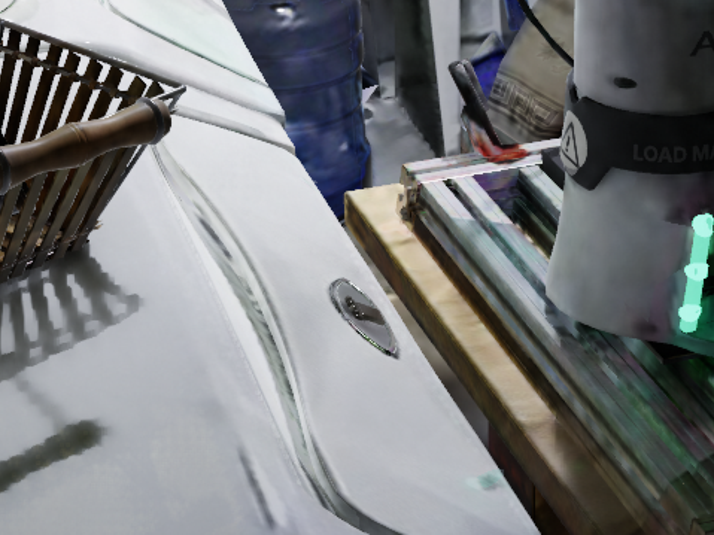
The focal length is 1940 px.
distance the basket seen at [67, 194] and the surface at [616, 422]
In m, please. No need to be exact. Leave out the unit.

0.3

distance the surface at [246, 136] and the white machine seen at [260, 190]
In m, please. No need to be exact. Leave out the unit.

0.1

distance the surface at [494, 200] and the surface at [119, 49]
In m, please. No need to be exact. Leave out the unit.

0.3

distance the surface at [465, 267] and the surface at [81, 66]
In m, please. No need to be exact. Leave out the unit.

0.3

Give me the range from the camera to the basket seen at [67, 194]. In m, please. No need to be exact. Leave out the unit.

1.0

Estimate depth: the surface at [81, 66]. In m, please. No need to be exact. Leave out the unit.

1.3

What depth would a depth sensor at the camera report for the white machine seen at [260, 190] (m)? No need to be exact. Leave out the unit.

1.3

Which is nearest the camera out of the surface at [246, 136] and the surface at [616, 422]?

surface at [616, 422]

